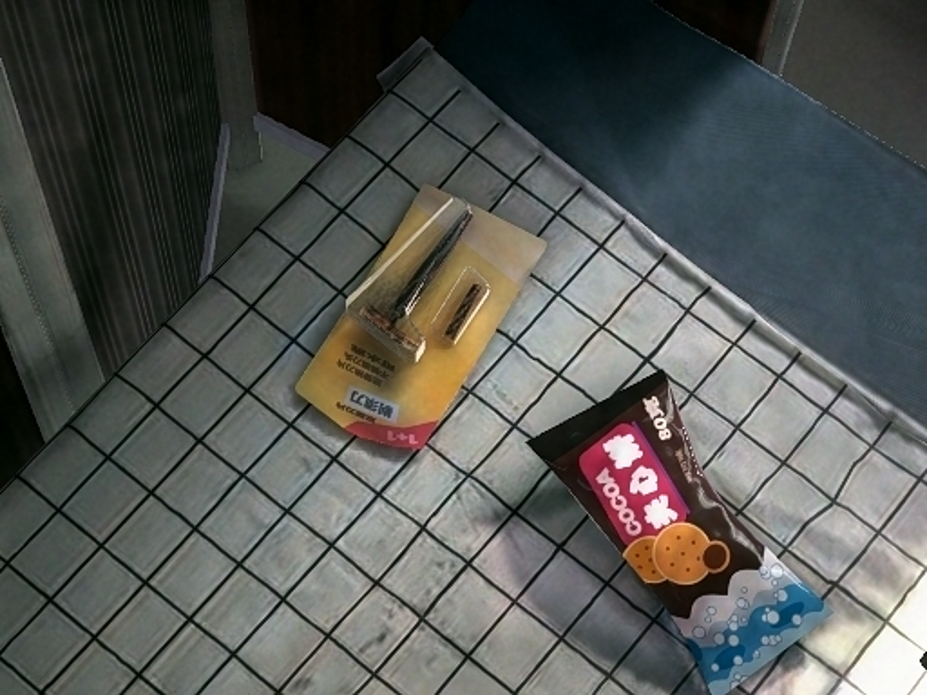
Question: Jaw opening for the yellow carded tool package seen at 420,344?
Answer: 0.09m

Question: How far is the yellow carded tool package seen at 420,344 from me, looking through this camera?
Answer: 1.40m

